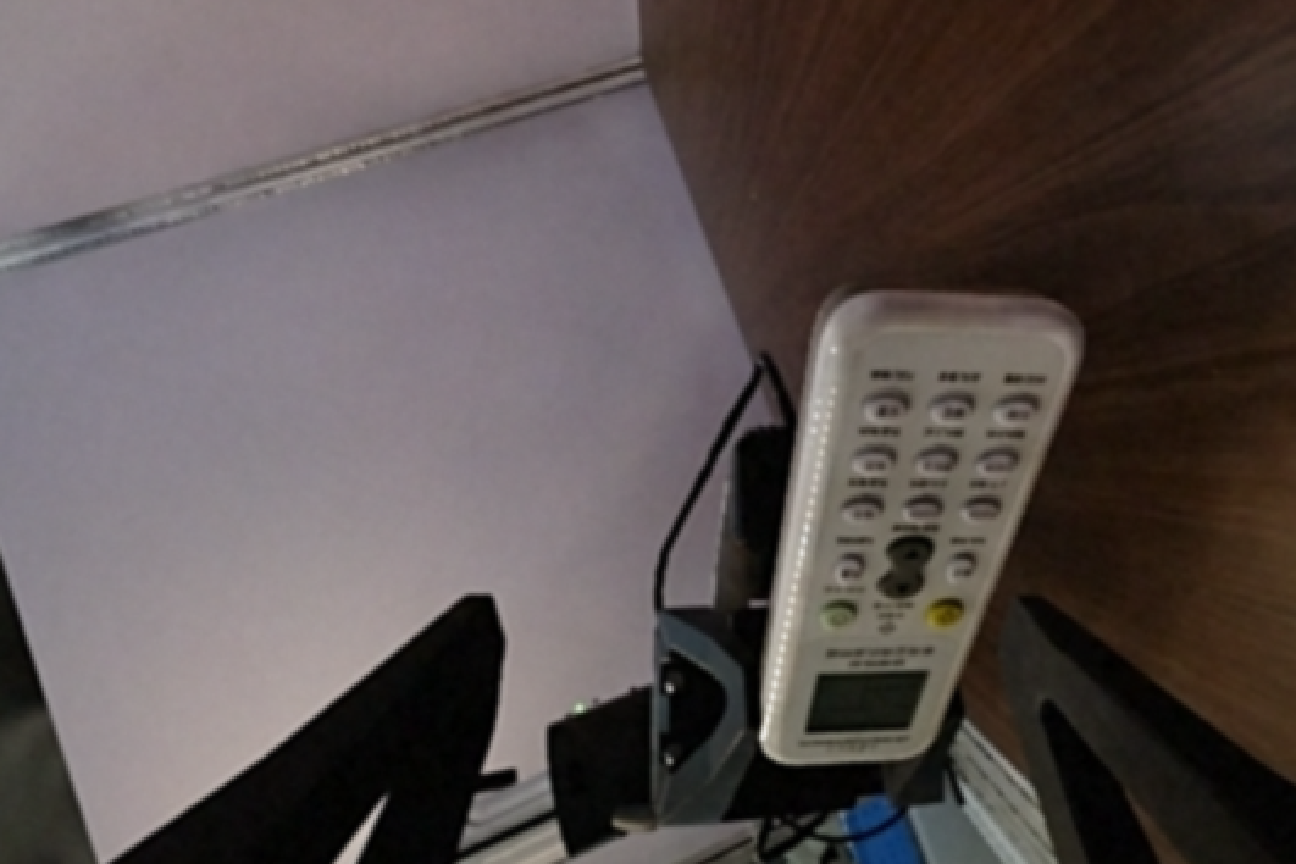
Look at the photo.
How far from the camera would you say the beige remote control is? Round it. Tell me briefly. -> The range from the camera to the beige remote control is 12 cm.
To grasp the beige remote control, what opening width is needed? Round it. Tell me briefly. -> Side to side, the width of the beige remote control is about 5 cm.
